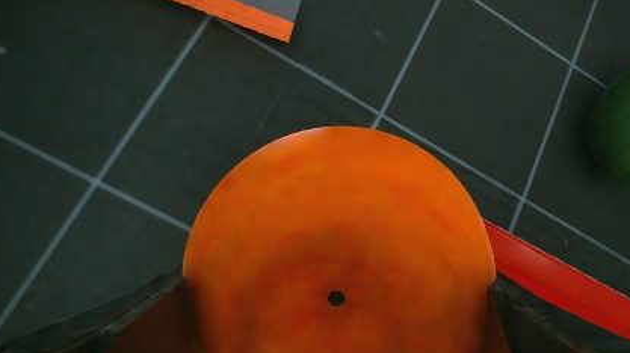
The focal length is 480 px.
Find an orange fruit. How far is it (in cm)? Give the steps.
Location: (336, 254)
Edges: (187, 297), (493, 257)
Size in the image = √((493 − 187)² + (297 − 257)²) = 309 px
True size ≈ 7.5 cm
Depth = focal length × true size / size in the image = 480 × 7.5 / 309 = 11.7 cm
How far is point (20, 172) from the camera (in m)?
0.224
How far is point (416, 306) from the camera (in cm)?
11.5
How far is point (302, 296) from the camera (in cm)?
12.2
